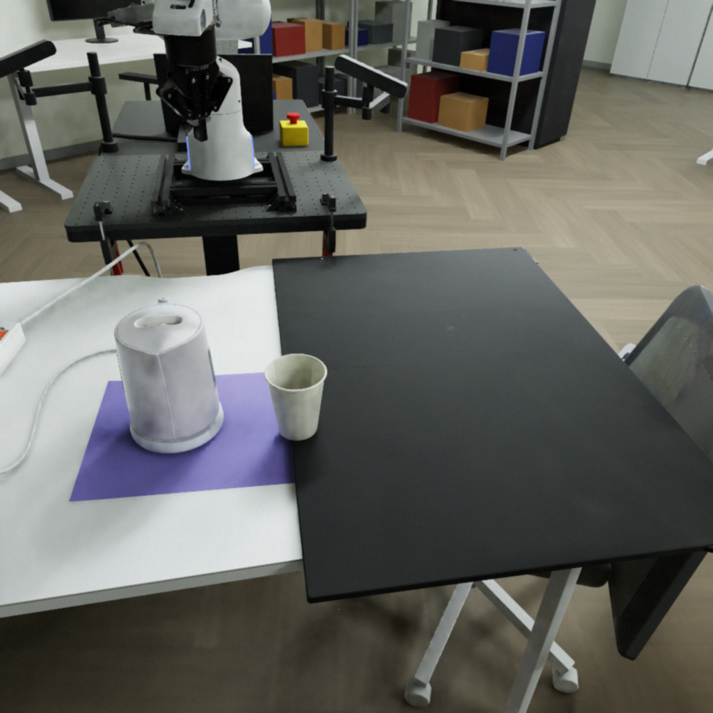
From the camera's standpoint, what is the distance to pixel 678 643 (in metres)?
1.440

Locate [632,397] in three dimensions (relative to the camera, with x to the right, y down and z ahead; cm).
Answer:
(45.8, 6.8, 101.1)

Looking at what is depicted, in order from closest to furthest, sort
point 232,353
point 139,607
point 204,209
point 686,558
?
point 686,558 < point 232,353 < point 204,209 < point 139,607

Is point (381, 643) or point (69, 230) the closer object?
point (69, 230)

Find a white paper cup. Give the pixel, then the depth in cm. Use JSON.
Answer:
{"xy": [292, 386], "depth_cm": 92.4}

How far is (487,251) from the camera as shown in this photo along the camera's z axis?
1.458 m

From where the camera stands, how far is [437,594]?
1.527 meters

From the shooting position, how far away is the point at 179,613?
4.805 feet

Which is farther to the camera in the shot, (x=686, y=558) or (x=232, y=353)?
(x=232, y=353)

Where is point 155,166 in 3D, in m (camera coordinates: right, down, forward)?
(-0.534, -0.504, 1.619)

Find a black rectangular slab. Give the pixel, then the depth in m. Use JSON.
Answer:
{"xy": [473, 361], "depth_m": 1.084}

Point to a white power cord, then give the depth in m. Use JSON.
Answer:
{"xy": [39, 408], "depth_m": 0.957}

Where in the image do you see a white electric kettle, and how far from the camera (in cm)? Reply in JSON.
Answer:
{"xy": [161, 350], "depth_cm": 79.2}

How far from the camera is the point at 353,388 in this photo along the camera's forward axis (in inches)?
39.73

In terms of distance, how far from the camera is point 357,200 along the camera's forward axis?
57.72 inches

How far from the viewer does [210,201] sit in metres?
1.407

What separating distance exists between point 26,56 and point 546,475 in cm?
139.7

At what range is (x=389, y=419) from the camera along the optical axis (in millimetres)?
948

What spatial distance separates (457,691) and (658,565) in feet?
1.962

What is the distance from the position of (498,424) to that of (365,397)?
0.702 feet

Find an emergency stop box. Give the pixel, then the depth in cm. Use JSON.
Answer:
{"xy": [296, 136], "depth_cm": 183.9}

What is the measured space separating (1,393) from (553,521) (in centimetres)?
87.2
